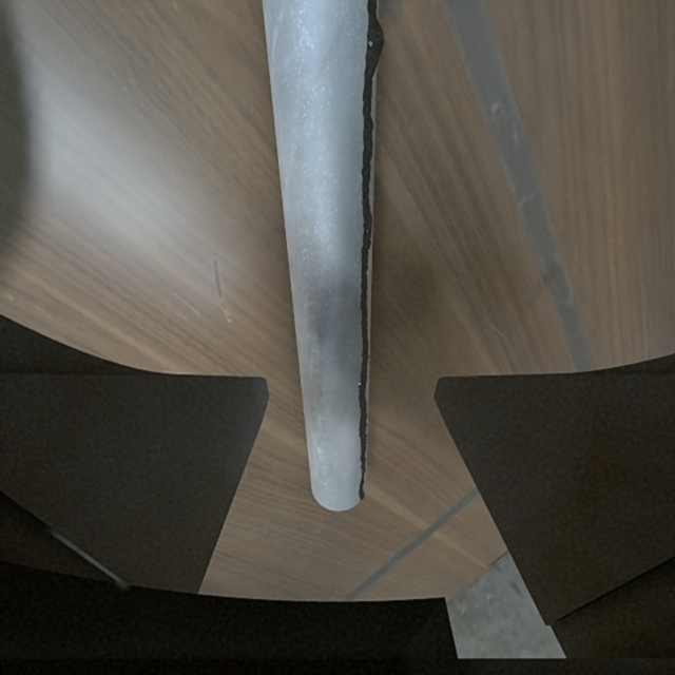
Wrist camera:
Not the pixel distance, the real one: how far is the white cylindrical roll seen at (320, 68) from the spot at (193, 132)? Answer: 2.7 inches
Not the pixel distance, the real one: how far is the spot at (332, 289) from the spot at (522, 136)? Answer: 6.7 inches
Not the pixel distance, the real one: how far is the spot at (146, 283) from the spot at (455, 497)? Answer: 15.0 inches
Not the pixel distance, the real one: how far is the spot at (292, 521) from the spot at (475, 174)? Answer: 12.9 inches
Which has more distance from the camera: the spot at (475, 174) or the white cylindrical roll seen at (320, 68)? Answer: The spot at (475, 174)
